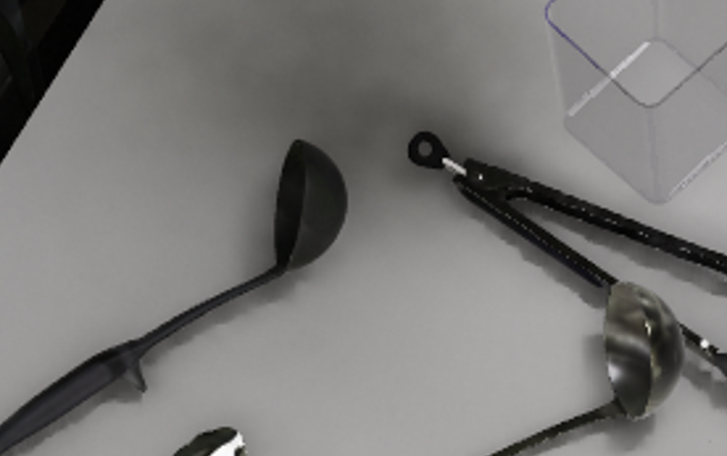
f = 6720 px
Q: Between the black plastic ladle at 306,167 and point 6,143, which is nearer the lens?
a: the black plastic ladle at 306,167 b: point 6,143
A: a
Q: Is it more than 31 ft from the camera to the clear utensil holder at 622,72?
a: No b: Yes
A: a
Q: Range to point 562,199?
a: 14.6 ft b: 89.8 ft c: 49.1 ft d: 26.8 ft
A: a
